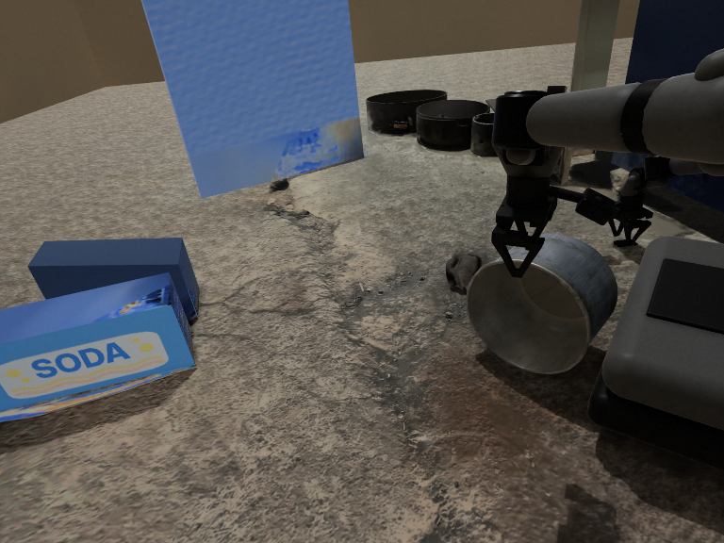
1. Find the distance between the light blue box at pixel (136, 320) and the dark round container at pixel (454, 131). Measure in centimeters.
approximately 158.0cm
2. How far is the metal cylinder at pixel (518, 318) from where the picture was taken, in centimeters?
approximately 114.1cm
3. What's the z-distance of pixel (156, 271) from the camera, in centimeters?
approximately 121.9cm
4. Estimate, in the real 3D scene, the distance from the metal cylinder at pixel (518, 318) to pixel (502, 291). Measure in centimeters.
approximately 7.0cm
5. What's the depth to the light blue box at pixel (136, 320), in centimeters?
approximately 103.1cm
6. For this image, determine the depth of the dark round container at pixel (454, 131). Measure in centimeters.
approximately 211.5cm
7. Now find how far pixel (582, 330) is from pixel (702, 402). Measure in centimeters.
approximately 36.5cm
